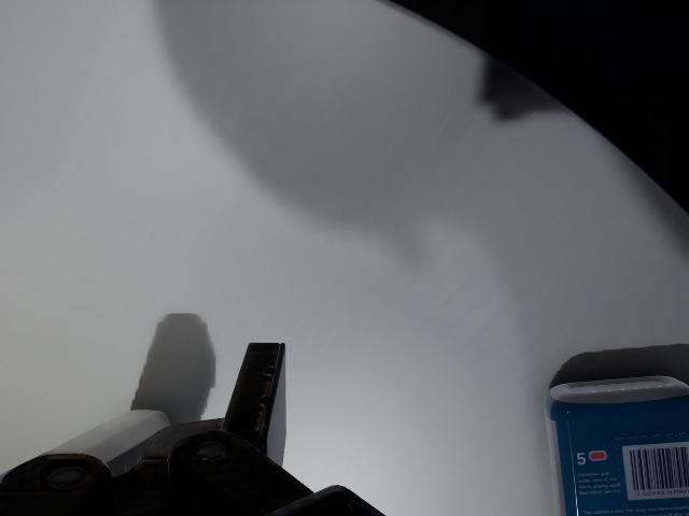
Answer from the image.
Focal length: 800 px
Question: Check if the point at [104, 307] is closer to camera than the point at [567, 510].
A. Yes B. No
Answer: B. No

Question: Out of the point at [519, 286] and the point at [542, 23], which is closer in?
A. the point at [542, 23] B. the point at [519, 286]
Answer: B. the point at [519, 286]

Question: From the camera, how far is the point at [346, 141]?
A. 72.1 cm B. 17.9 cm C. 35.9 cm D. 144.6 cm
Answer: C. 35.9 cm

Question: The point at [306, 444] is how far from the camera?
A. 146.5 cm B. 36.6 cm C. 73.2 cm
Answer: B. 36.6 cm

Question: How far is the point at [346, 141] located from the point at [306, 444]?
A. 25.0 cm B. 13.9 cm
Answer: B. 13.9 cm

